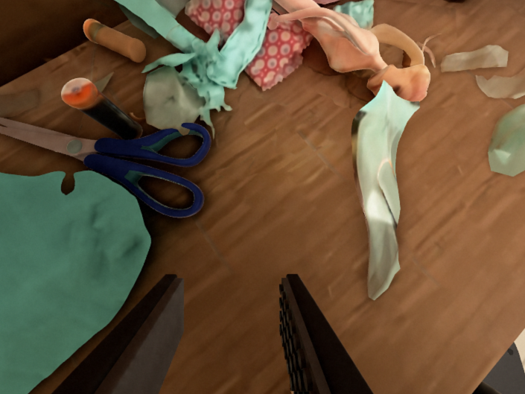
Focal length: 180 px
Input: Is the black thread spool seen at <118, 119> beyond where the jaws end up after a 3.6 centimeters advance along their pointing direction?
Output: Yep.
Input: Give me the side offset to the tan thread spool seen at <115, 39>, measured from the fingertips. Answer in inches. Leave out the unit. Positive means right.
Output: -4.9
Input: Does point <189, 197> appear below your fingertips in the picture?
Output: Nope.
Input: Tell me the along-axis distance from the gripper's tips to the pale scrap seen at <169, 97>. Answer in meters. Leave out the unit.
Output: 0.095
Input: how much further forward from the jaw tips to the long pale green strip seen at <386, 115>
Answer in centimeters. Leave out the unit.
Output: 6.4
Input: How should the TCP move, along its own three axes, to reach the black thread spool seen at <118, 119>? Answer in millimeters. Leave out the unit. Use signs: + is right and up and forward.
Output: [-97, 91, 78]
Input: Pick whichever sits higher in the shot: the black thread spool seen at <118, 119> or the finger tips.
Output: The black thread spool seen at <118, 119>.
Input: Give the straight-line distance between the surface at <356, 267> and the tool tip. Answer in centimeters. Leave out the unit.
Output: 12.5
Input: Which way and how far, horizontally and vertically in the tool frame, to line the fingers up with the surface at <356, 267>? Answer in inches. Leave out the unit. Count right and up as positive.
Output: [3.7, -1.1]
